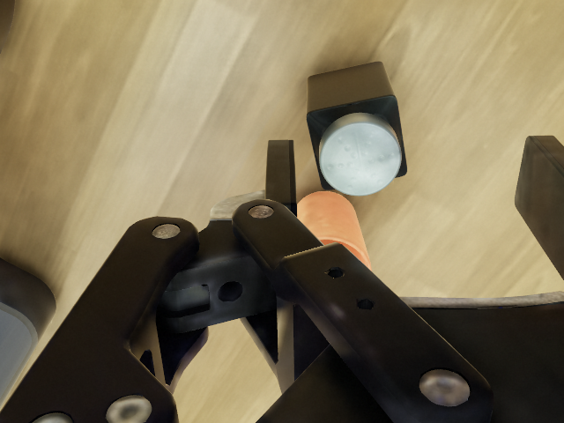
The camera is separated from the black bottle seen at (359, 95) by 23.6 cm.
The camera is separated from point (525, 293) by 33.1 cm.
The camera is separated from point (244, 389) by 37.6 cm.
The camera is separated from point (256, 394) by 37.7 cm.
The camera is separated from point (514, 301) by 10.0 cm.
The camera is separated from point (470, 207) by 30.7 cm.
